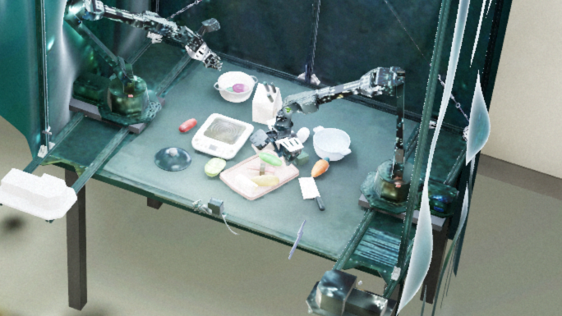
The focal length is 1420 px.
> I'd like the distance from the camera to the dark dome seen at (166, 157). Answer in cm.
Approximately 452 centimeters.
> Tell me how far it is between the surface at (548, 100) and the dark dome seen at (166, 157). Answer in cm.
Around 171 centimeters.
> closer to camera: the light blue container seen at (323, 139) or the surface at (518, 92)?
The light blue container seen at (323, 139) sits closer.
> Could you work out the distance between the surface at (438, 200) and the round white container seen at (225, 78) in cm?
About 93 centimeters, straight-line.
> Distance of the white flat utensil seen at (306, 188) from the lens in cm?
It's about 447 centimeters away.
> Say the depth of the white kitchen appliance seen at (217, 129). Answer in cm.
Depth: 462 centimeters.
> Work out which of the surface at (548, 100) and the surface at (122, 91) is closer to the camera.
The surface at (122, 91) is closer to the camera.
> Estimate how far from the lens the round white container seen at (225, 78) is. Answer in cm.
The depth is 484 centimeters.
